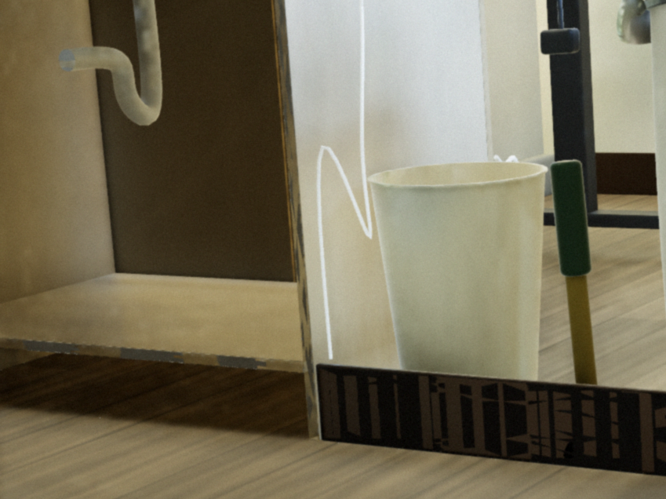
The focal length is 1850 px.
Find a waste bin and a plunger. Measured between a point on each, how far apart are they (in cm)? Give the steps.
Waste bin: pixel (489, 242), depth ≈ 261.5 cm
Plunger: pixel (575, 271), depth ≈ 248.8 cm
Gap across the image ≈ 12.4 cm
Depth gap = 261.5 - 248.8 = 12.7 cm
Straight-line distance = sqrt(gap across the image^2 + depth gap^2) = sqrt(12.4^2 + 12.7^2) = 17.7 cm
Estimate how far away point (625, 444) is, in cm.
244.2
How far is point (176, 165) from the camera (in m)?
3.418
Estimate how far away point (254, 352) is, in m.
2.762
